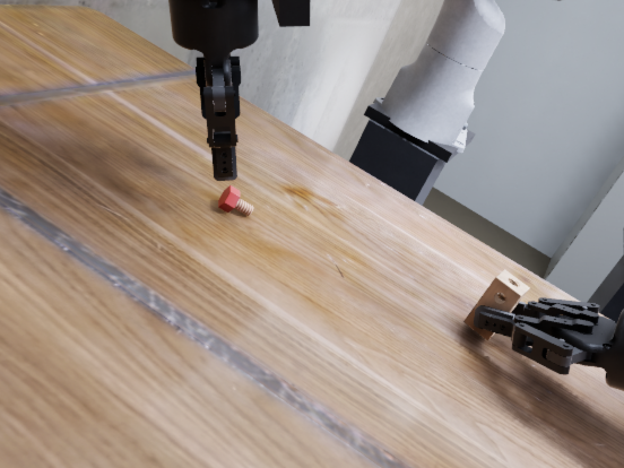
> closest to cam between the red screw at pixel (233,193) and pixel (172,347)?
Pixel (172,347)
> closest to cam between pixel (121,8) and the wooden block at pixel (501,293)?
The wooden block at pixel (501,293)
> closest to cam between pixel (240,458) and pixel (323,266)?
Pixel (240,458)
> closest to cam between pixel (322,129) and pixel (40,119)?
Pixel (40,119)
